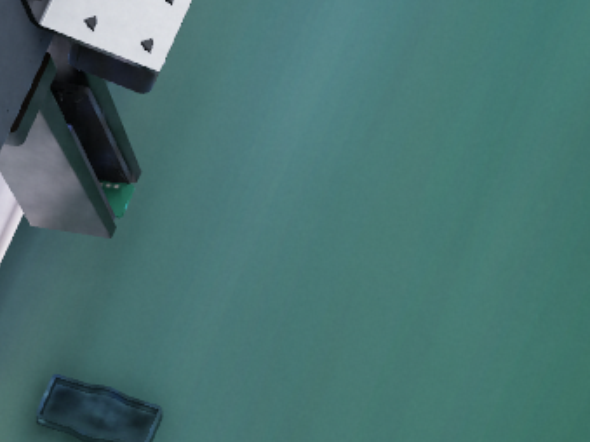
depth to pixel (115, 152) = 1.98 m
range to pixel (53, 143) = 1.95 m
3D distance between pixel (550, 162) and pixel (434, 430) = 0.09 m
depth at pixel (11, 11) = 1.89 m
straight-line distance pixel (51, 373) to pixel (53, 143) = 0.11 m
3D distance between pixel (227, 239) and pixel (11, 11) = 0.19 m
